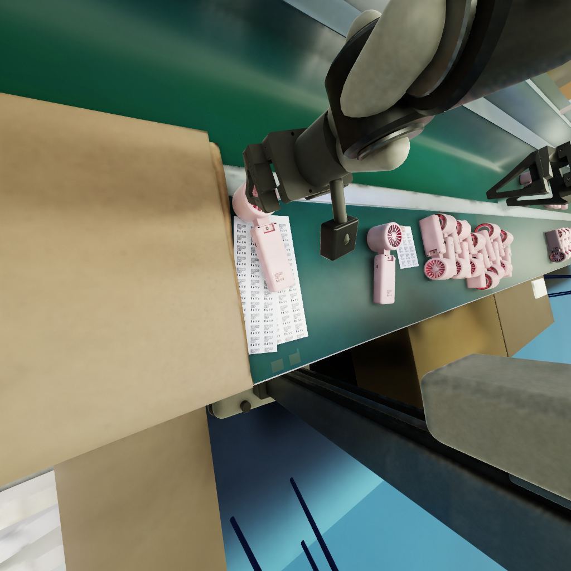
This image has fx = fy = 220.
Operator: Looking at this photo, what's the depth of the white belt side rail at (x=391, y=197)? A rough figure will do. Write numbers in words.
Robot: Twenty-three inches.
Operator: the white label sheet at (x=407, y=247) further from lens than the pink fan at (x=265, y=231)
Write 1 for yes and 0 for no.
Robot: 1
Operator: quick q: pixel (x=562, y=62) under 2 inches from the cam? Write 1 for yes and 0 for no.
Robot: 0
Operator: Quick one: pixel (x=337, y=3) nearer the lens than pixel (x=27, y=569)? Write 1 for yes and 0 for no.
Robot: 0
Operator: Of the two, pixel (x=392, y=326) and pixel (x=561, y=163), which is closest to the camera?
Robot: Pixel (x=561, y=163).
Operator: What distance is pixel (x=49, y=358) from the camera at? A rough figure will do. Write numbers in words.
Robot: Nine inches.
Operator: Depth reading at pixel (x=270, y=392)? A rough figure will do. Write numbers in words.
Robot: Thirty-three inches.
